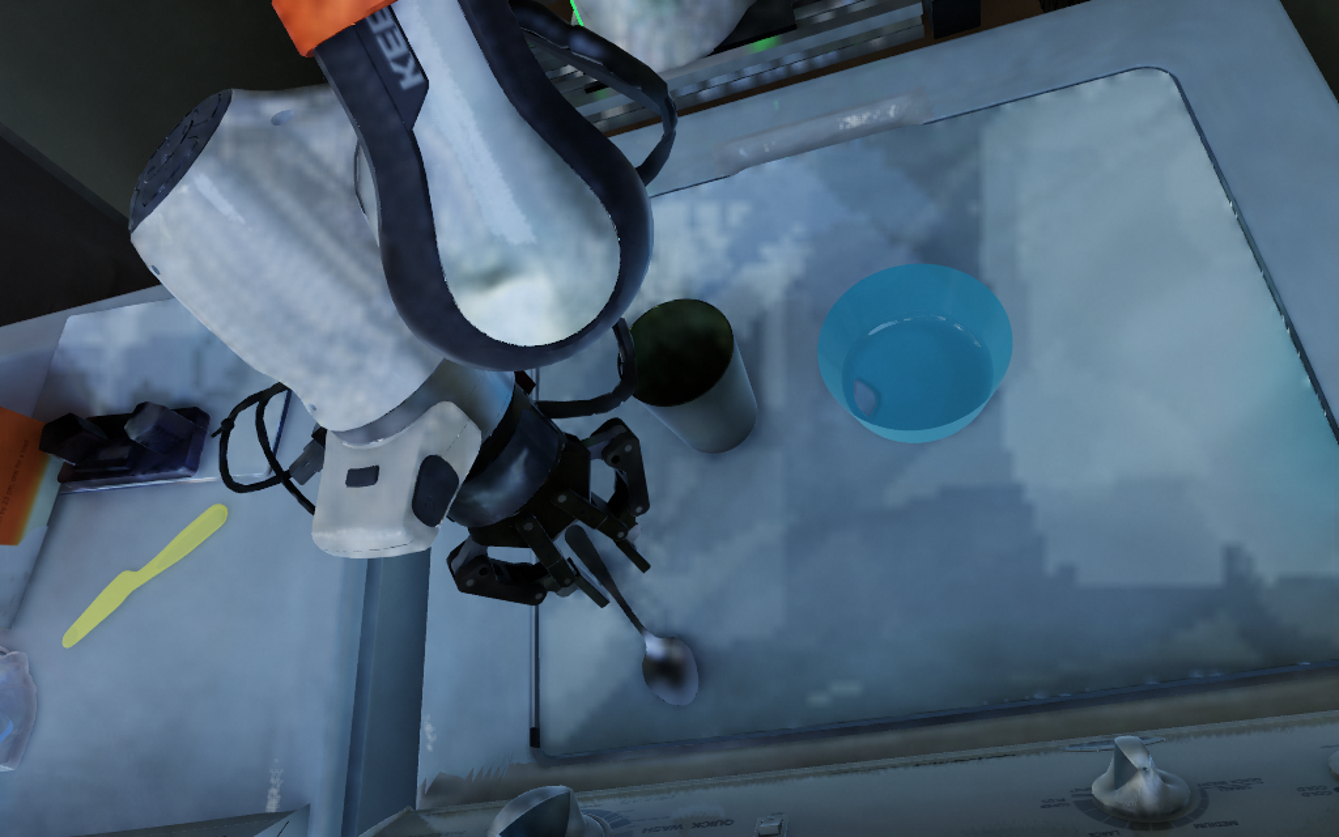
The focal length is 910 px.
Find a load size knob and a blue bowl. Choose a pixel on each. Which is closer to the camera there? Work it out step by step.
Load size knob: at (1142, 789), depth ≈ 38.4 cm
Blue bowl: at (895, 332), depth ≈ 63.3 cm
Compare the depths: 38.4 < 63.3
Closer to the camera: load size knob
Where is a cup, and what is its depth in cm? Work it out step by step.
Position in the image: (706, 378)
Opposite edges: (662, 303), (712, 453)
Apparent size = √((712 − 662)² + (453 − 303)²) = 158 px
True size ≈ 11.0 cm
Distance = focal length × true size / apparent size = 910 × 11.0 / 158 = 63.4 cm
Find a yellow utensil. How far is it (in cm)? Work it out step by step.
Position in the image: (212, 514)
Opposite edges: (64, 635), (226, 506)
Apparent size = √((226 − 64)² + (635 − 506)²) = 207 px
True size ≈ 17.0 cm
Distance = focal length × true size / apparent size = 910 × 17.0 / 207 = 74.7 cm
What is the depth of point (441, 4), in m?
0.28
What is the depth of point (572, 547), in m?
0.64
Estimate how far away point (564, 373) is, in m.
0.71
